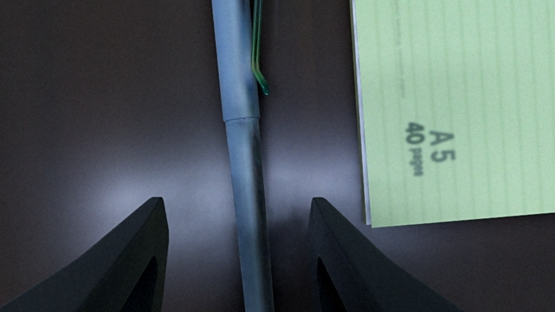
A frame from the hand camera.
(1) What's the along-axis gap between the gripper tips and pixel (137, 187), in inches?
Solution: around 1.8 inches
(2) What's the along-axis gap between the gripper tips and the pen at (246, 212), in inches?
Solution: around 1.1 inches
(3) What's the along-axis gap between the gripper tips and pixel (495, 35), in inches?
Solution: around 2.6 inches
